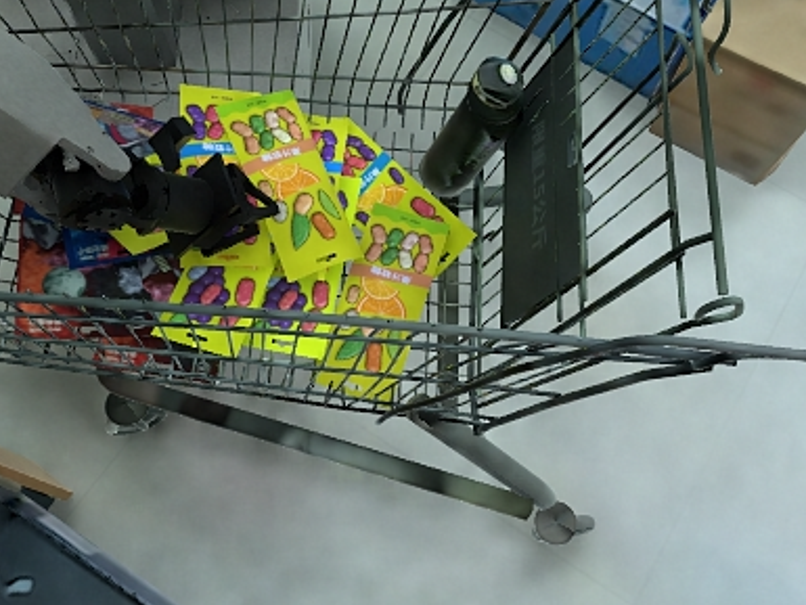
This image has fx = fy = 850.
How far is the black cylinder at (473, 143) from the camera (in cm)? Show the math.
True size ~ 6.7 cm
Endpoints: (446, 121), (491, 158)
Size in the image = sqrt((491 - 446)**2 + (158 - 121)**2) = 58 px
Depth = focal length * true size / size in the image = 850 * 6.7 / 58 = 98.2 cm
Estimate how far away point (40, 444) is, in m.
1.342
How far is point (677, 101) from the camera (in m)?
1.516
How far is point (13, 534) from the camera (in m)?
1.121
